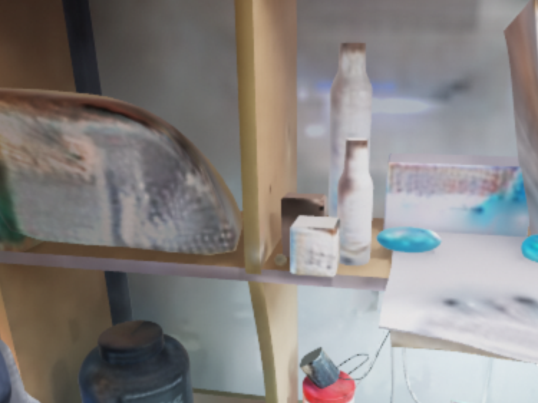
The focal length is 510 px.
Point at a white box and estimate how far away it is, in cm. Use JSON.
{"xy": [314, 234], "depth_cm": 60.2}
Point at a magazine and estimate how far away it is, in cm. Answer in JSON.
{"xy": [452, 309], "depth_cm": 54.8}
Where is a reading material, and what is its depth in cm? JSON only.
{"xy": [531, 48], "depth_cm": 55.4}
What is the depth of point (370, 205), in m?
0.64
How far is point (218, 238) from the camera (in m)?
0.65
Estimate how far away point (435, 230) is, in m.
0.76
